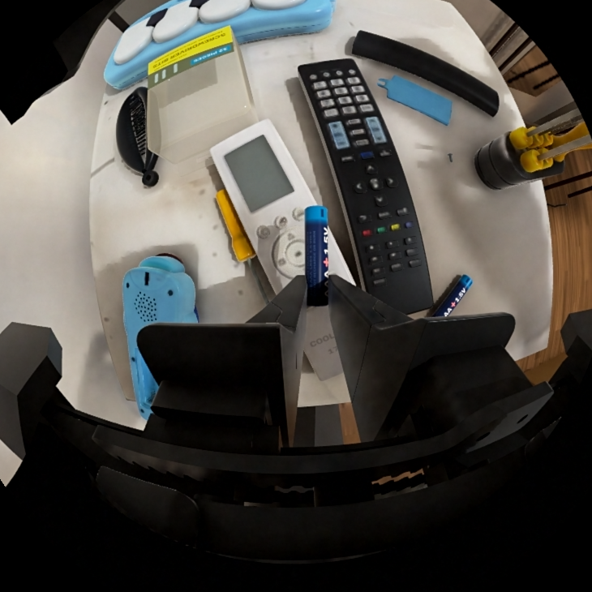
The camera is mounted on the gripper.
**how far is the black elongated bar @ x=420, y=61 from the blue battery cover @ x=417, y=100 in real life**
47mm

**Depth check: which is nearer the camera, the black hair clip @ x=134, y=105 or the clear plastic case @ x=189, y=90?**
The clear plastic case

**Work out how far the black tv remote @ x=353, y=131 is from the camera's viewpoint.**
136mm

**270mm: is the black elongated bar @ x=420, y=61 farther than that from the camera? Reply YES or NO.**
NO

**Which is nearer in depth, the blue battery cover @ x=417, y=100 or the spot at x=292, y=325?**
The spot at x=292, y=325

**What depth would a depth sensor at the camera report for the spot at x=259, y=212?**
154mm

**please estimate depth for the spot at x=229, y=52**
116mm

